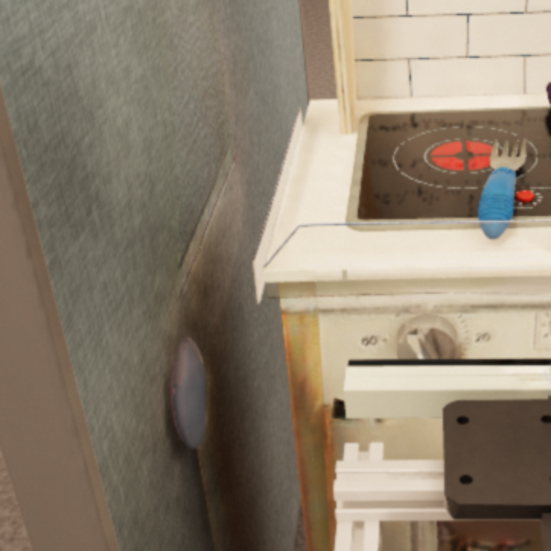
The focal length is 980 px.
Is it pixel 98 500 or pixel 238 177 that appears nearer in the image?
pixel 98 500

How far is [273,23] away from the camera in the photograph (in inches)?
46.45

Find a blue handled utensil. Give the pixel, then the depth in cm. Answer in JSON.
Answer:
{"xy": [501, 200], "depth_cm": 63.2}

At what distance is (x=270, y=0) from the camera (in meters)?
1.16

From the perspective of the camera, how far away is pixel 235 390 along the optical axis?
3.037 ft

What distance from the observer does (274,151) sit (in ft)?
3.85

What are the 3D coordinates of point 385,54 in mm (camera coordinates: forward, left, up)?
(825, -94, 189)

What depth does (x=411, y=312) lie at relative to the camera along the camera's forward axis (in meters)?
0.64

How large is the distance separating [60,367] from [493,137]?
0.40 meters

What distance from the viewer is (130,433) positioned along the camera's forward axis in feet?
2.02

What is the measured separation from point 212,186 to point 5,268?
1.275ft

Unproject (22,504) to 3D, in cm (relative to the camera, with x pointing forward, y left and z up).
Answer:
(55.3, 13.6, -12.4)

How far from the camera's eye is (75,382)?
1.709ft

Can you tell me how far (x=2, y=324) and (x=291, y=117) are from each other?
0.88 meters

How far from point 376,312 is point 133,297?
0.16 metres

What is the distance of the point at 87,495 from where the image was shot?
1.785 feet
